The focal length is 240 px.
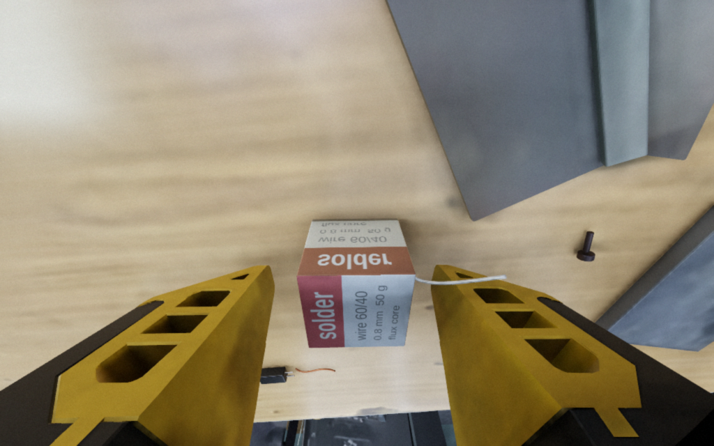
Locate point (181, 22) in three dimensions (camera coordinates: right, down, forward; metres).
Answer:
(-0.049, -0.056, 0.068)

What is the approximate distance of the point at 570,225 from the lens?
0.344ft

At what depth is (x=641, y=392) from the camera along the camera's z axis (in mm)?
40

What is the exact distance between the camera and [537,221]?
10.4 cm

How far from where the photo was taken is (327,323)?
0.268ft

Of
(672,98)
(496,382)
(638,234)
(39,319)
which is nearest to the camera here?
(496,382)

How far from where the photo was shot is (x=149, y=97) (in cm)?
7.7

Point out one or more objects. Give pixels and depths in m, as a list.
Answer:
- small black fastener (581, 255): 0.108 m
- small electronic component (282, 372): 0.150 m

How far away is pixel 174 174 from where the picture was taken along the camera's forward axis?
9.0 centimetres

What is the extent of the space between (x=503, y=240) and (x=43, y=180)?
183mm

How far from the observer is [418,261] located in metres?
0.11

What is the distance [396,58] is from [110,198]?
0.381 ft

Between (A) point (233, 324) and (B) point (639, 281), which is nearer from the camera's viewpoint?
(A) point (233, 324)

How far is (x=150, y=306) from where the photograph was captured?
0.06 metres

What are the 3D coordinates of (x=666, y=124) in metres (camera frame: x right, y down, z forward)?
(0.103, -0.033, 0.081)

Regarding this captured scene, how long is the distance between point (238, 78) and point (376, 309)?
0.08 meters

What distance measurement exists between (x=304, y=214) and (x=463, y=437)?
0.290 ft
